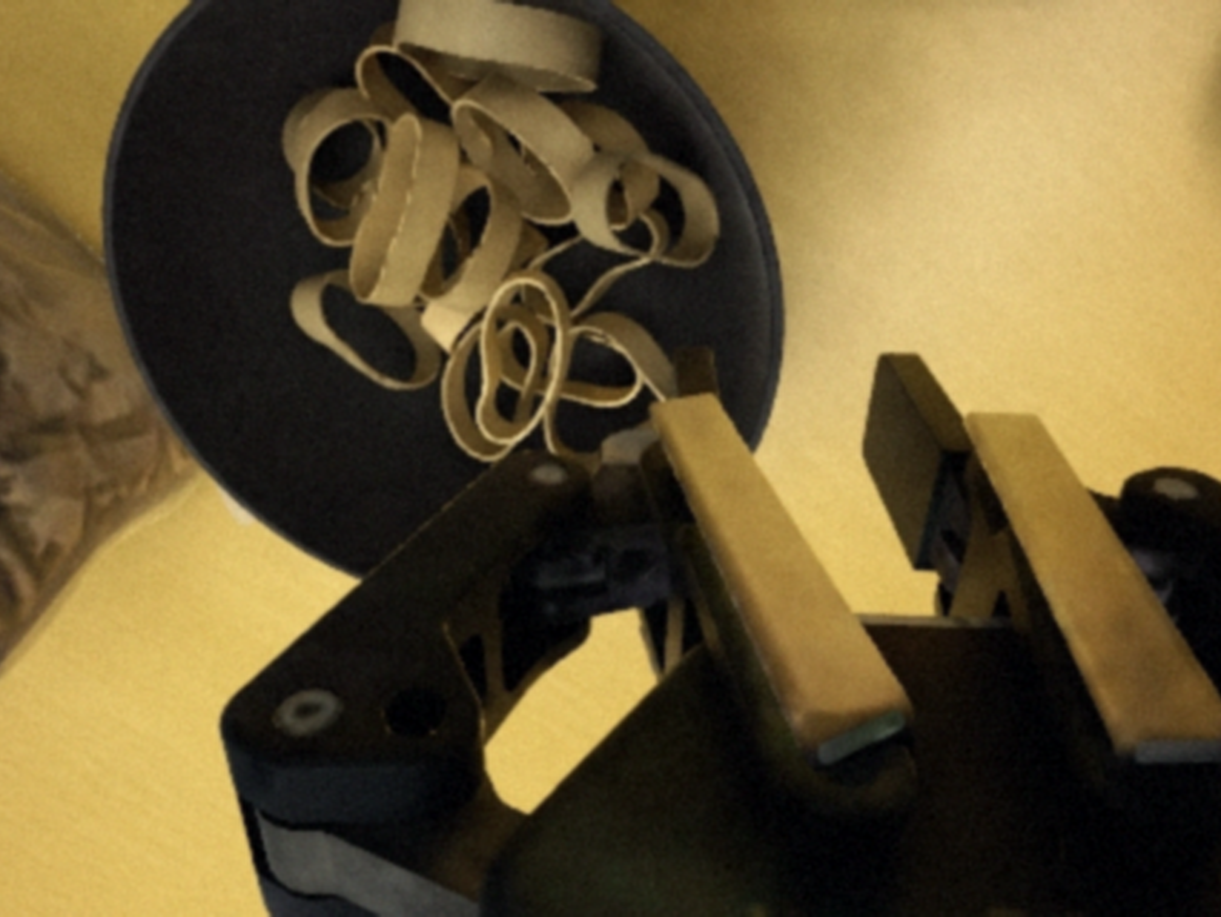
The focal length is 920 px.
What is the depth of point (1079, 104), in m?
0.235
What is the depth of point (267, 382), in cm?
28.3
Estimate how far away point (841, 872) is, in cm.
7.3
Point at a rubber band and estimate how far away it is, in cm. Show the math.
Location: (491, 371)
Endpoints: (520, 437), (532, 269)
Span in pixels = √((532 − 520)² + (437 − 269)²) = 168 px
Actual span ≈ 5.0 cm
Depth = focal length × actual span ÷ span in pixels = 920 × 5.0 ÷ 168 = 27.4 cm
